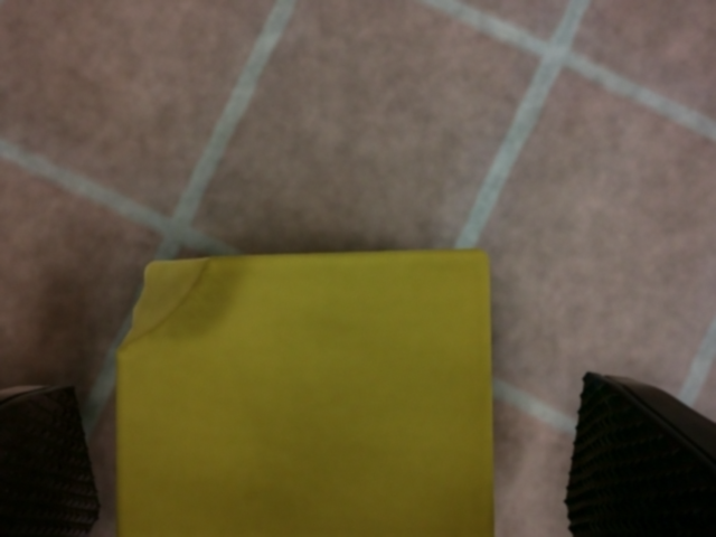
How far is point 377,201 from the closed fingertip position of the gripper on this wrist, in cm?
3.3

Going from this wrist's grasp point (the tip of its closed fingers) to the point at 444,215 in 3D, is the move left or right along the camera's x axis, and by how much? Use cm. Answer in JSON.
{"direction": "right", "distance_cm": 1.7}

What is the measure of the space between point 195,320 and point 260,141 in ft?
0.137

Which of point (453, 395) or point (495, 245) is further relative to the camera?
point (495, 245)

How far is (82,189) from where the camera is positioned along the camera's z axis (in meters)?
0.091

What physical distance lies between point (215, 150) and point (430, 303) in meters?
0.048

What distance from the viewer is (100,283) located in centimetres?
9.0

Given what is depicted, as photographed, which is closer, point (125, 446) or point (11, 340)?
point (125, 446)

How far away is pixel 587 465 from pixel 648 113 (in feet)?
0.172

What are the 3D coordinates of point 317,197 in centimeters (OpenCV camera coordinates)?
(-0.6, -1.0, 9.1)

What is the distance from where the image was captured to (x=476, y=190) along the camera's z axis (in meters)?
0.091

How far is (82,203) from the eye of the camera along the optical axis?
9.0 cm

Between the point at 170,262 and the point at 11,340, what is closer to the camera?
the point at 170,262

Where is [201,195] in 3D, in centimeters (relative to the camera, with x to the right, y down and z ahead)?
(-2.3, -1.1, 9.1)

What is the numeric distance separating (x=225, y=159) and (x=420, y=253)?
0.146 feet

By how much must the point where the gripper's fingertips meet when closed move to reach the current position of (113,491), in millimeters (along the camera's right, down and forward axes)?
(-31, 12, 13)

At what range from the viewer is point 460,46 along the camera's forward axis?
91mm

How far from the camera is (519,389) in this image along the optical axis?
9.1 centimetres

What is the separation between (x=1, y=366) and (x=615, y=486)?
82mm

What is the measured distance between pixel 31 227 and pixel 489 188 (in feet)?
0.219

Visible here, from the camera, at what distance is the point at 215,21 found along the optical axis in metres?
0.091

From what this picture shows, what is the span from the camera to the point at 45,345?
0.090m

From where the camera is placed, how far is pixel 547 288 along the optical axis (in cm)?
9.1

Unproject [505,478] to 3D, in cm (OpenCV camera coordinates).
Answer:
(2.1, 3.0, 9.0)
